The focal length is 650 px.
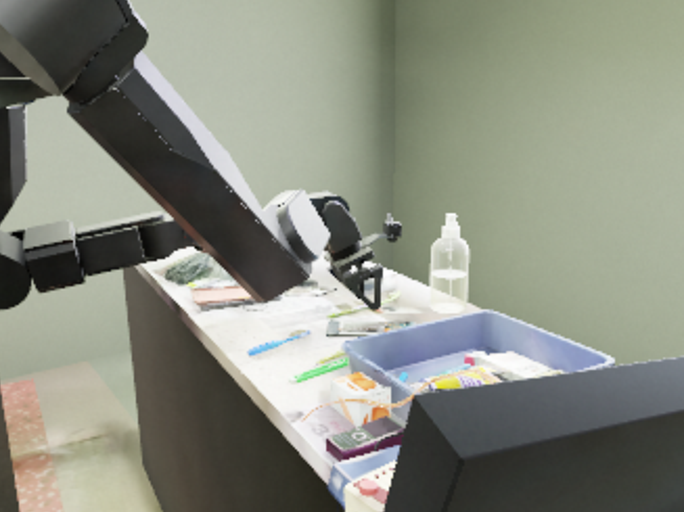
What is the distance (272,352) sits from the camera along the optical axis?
107.5 centimetres

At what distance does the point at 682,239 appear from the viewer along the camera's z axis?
2572 millimetres

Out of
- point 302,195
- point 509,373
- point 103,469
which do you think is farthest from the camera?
point 103,469

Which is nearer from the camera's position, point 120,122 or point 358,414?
point 120,122

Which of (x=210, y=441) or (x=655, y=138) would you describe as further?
(x=655, y=138)

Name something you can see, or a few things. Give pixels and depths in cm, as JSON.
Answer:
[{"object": "clear bottle", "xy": [446, 287], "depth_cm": 123.3}, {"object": "crumpled plastic bag", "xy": [197, 262], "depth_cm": 148.3}, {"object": "pink phone back cover", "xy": [226, 291], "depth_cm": 136.2}]

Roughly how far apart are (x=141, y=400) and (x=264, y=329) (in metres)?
1.041

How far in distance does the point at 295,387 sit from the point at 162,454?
105.2 centimetres

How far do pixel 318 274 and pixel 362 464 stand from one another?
0.868m

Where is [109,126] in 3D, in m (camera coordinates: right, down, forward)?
(-0.225, -0.125, 0.621)

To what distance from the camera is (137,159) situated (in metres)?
0.649

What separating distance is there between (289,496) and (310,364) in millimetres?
203

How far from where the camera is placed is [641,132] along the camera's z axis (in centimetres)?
264.8

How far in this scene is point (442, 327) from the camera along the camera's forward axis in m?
1.033

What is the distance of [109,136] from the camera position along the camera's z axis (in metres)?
0.627

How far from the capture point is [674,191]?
101.25 inches

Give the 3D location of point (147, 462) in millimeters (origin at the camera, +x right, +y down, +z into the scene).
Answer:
(-640, 680, 2089)

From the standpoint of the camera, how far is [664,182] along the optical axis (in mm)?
2601
